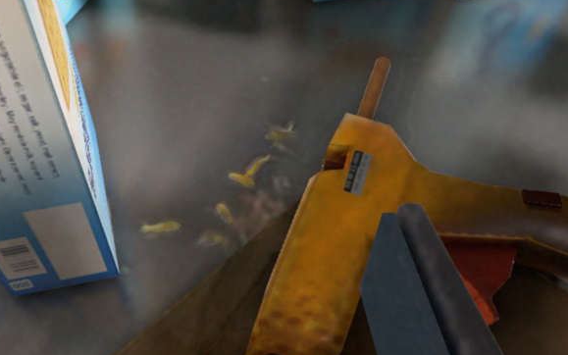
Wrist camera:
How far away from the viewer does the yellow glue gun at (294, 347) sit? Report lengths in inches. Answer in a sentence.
The yellow glue gun at (294, 347) sits 8.9 inches from the camera.

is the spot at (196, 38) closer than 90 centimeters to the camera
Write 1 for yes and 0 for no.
1

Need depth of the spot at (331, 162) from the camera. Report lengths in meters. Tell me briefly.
The spot at (331, 162) is at a depth of 0.298 meters.

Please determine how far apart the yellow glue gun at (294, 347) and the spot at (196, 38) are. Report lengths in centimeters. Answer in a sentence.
A straight line from the yellow glue gun at (294, 347) to the spot at (196, 38) would be 25.9 centimeters long.

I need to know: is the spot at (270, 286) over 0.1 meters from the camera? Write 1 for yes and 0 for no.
1

